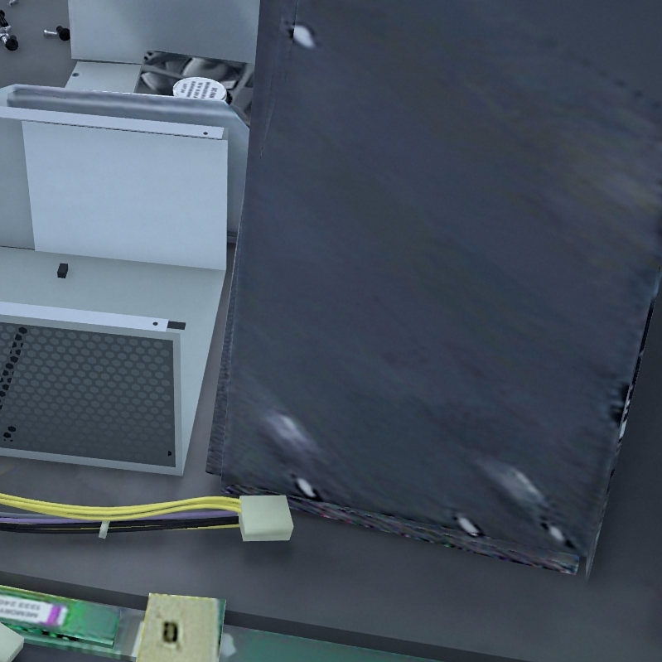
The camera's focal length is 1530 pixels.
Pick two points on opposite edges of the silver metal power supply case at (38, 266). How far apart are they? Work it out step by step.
True span ≈ 16.6 cm
Endpoints: (17, 457), (56, 111)
Span in pixels = √((56 − 17)² + (457 − 111)²) = 348 px
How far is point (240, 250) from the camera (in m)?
0.577
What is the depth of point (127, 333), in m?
0.630
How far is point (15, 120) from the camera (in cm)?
74.0
